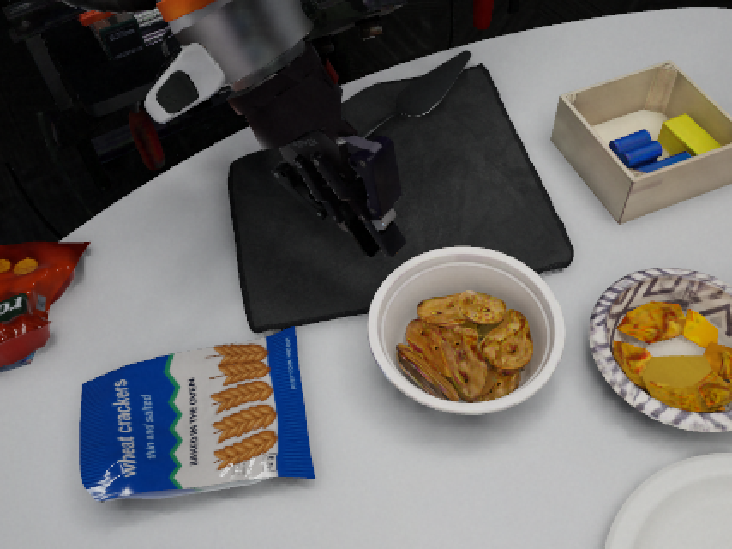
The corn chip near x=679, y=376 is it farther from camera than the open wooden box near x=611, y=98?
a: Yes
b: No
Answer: b
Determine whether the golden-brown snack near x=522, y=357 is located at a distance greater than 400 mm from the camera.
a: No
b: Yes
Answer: b
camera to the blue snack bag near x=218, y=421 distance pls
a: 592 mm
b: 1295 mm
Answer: a
